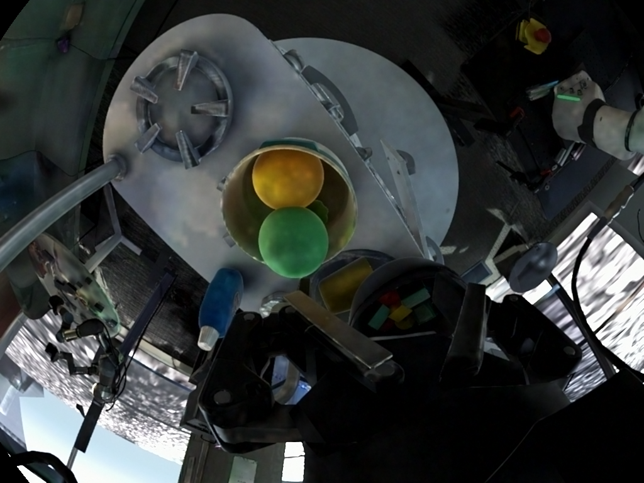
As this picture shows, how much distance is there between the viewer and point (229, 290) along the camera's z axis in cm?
33.6

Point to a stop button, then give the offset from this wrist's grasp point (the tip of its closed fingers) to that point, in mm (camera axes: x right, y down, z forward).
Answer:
(531, 38), offset (456, -501, 162)

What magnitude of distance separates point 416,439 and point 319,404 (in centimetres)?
3.9

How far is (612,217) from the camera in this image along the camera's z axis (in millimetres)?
106

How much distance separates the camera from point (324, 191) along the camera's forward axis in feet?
0.90

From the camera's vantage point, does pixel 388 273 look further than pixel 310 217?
Yes

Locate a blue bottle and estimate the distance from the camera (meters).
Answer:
(222,299), 0.323 meters

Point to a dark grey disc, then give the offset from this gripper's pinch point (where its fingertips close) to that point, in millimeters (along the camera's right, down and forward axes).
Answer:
[534,265], offset (1408, 138, 1190)

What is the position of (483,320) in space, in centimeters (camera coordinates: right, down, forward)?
(6.0, 3.0, 8.2)

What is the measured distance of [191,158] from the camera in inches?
10.16

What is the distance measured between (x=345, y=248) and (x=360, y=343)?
27.3 cm

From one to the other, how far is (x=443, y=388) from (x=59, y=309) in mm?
1752

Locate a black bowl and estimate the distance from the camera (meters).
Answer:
(382, 273), 0.302 meters

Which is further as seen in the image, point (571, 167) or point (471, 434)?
point (571, 167)

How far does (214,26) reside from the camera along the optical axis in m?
0.20

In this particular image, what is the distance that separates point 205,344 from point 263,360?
21.8 cm

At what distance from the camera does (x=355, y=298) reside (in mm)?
321

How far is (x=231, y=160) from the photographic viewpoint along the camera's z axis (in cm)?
28.6

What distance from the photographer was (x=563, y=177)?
0.56 meters

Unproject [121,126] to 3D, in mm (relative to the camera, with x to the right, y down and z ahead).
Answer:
(-270, -154, 254)

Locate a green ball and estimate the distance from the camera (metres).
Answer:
[286, 231], 0.202 metres

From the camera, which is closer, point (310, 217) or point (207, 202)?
point (310, 217)
